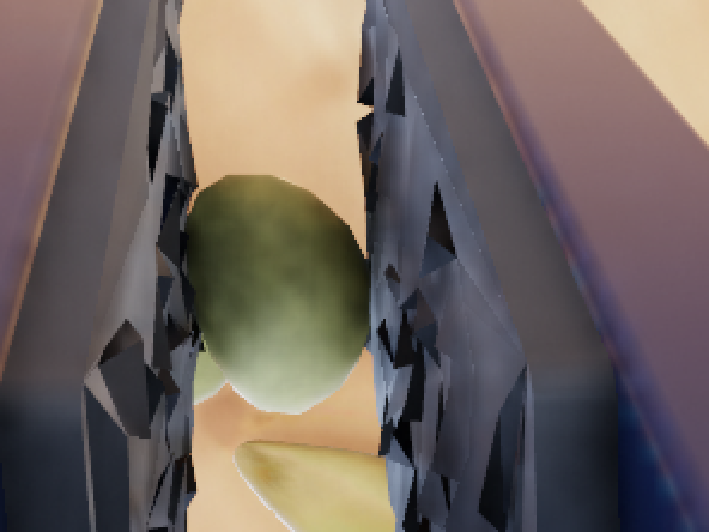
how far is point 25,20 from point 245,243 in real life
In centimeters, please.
Approximately 2.4 cm.

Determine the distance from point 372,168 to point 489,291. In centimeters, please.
Approximately 3.8 cm.

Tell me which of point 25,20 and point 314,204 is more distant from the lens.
Point 314,204.

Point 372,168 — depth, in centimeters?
Approximately 8.2 cm.

